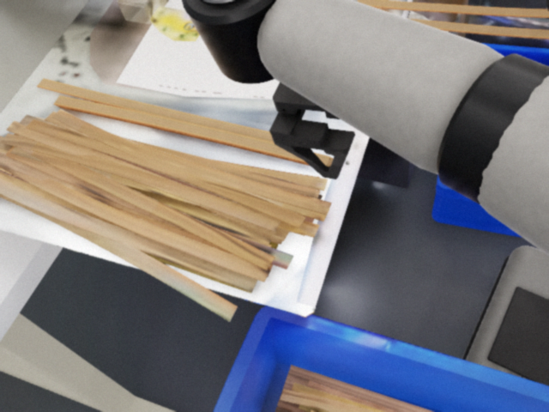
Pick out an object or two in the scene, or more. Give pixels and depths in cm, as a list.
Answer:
- brown stick (323,207): 60.3 cm

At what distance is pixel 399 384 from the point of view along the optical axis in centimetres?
85.5

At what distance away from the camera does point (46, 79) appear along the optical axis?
0.805 meters

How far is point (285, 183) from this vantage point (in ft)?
2.077

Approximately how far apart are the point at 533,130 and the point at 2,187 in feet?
2.139

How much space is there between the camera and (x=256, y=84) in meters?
0.744

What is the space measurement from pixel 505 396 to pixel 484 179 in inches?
24.48

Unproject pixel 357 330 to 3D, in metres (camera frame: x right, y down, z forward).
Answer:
(0.118, 0.176, 0.775)

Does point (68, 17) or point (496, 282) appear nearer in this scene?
point (68, 17)

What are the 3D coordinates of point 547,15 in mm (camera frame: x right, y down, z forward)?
(377, -262, 752)

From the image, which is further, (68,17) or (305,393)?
(68,17)

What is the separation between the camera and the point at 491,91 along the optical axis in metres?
0.215

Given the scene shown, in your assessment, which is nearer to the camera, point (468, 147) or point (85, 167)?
point (468, 147)

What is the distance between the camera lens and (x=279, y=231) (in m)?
0.603

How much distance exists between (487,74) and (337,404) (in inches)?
26.54

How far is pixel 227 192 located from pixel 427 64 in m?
0.414

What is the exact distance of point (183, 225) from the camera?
61.1 centimetres

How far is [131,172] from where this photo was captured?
0.662 meters
